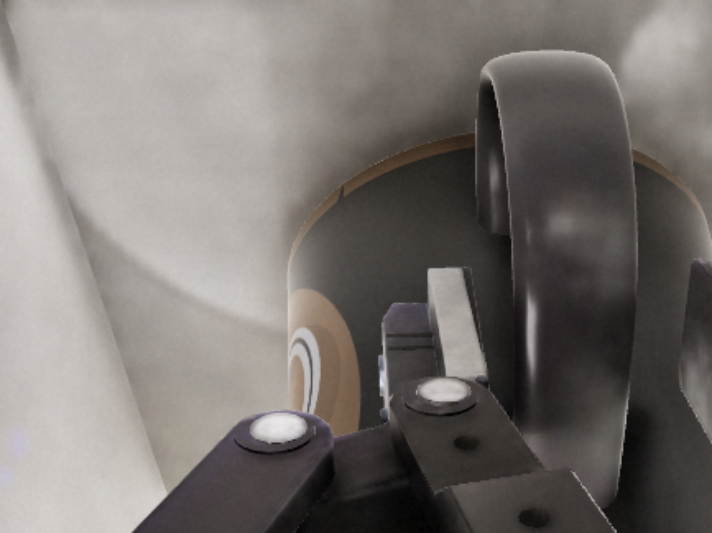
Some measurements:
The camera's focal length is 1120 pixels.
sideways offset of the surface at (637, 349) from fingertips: right by 1.2 cm
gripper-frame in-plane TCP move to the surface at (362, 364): left by 3.3 cm; down by 1.5 cm
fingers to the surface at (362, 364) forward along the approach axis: 1.5 cm
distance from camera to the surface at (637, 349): 18.2 cm
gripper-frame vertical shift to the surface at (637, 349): down by 0.9 cm
